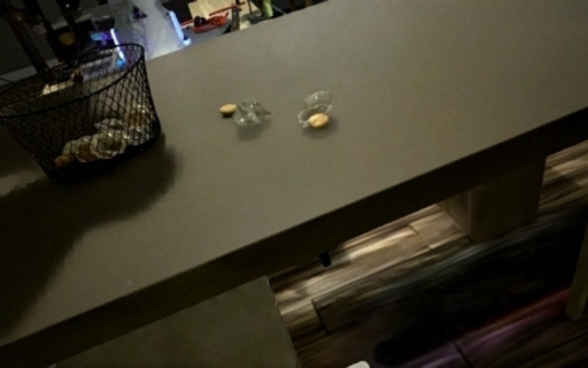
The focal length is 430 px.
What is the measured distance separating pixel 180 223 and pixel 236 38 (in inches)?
21.60

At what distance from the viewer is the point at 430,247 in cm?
151.5

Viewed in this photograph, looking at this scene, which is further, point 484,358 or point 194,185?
point 484,358

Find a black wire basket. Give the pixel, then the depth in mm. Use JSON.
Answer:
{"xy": [76, 179], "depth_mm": 531}

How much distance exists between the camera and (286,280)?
1542 mm

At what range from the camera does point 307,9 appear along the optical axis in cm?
91.2

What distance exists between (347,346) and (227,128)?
0.946 m

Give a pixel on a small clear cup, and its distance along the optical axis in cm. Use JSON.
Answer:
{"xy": [316, 106], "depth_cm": 48.2}

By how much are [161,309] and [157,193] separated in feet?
0.461

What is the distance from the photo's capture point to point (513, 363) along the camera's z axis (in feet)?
3.745

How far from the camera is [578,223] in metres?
1.458

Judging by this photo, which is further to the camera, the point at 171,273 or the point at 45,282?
the point at 45,282

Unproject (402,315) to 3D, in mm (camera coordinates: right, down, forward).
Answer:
(335, 406, 1327)

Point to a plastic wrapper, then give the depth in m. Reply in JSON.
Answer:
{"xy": [256, 113], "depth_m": 0.529}

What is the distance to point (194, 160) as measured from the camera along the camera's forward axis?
0.515 metres

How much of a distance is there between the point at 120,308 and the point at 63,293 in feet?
0.189

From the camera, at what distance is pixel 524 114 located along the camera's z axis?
44.2cm

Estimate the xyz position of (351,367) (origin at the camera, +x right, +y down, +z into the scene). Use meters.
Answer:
(0.031, 0.097, 0.228)

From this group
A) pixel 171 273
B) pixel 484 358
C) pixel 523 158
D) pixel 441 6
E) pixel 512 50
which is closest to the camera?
pixel 171 273

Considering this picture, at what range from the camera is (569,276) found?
1.309 metres
